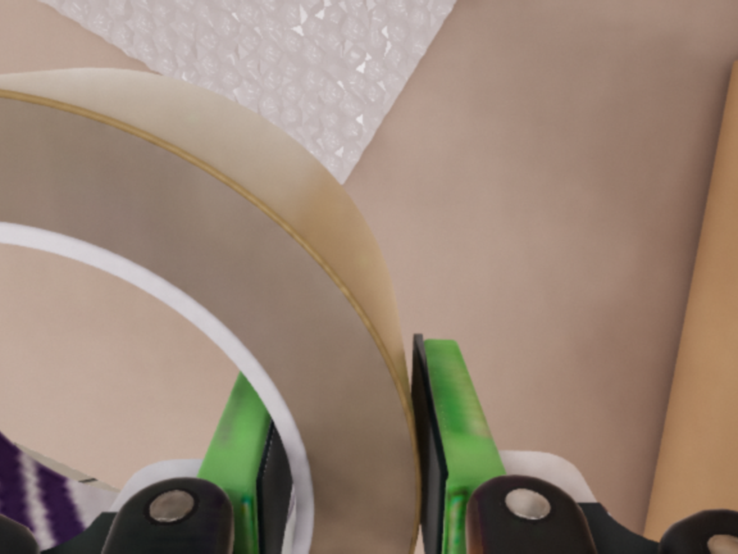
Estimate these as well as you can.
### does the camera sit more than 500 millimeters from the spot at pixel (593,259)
no

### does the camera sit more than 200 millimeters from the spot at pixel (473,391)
no

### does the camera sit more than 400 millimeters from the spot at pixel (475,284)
no

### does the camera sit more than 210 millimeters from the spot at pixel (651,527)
yes

